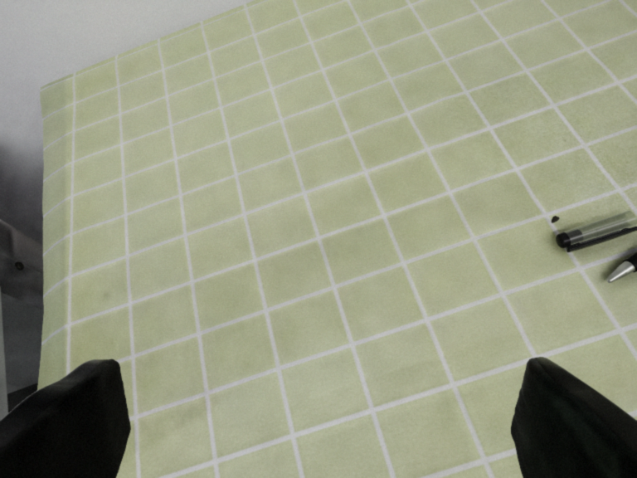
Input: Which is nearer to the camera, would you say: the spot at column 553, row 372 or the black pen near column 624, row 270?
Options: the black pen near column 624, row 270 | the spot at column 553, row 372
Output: the spot at column 553, row 372
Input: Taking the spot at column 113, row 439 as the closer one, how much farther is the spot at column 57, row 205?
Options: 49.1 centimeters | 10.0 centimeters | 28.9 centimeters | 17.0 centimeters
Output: 28.9 centimeters
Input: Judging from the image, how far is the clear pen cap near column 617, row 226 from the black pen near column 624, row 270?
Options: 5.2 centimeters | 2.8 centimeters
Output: 2.8 centimeters
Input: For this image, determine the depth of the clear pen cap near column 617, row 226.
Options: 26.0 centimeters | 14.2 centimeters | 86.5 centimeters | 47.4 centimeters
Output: 26.0 centimeters
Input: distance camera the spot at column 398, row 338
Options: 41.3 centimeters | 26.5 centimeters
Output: 26.5 centimeters
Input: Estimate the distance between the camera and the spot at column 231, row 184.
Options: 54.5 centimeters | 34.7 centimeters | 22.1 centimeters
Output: 34.7 centimeters
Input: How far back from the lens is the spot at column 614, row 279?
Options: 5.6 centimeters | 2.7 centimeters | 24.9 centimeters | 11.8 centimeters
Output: 24.9 centimeters
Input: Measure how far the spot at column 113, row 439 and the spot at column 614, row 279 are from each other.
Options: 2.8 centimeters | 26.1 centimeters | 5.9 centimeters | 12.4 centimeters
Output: 26.1 centimeters
